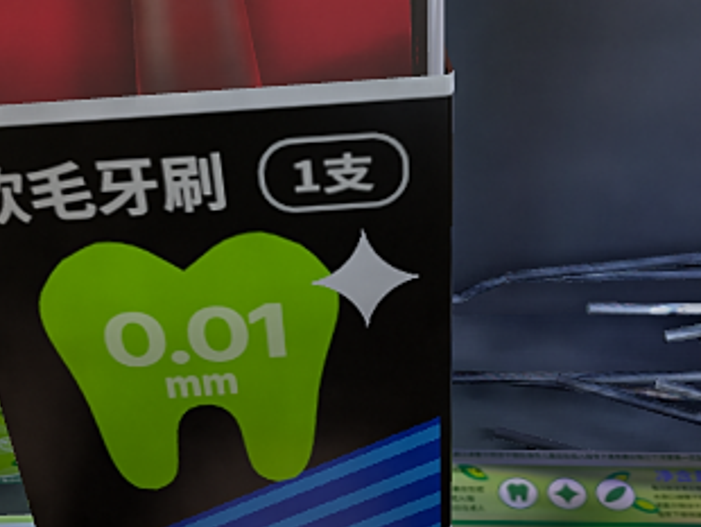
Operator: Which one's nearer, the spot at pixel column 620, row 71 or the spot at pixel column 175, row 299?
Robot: the spot at pixel column 175, row 299
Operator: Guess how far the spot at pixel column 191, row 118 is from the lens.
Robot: 8.4 centimeters
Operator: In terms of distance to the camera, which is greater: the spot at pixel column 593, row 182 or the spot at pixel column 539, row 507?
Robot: the spot at pixel column 593, row 182
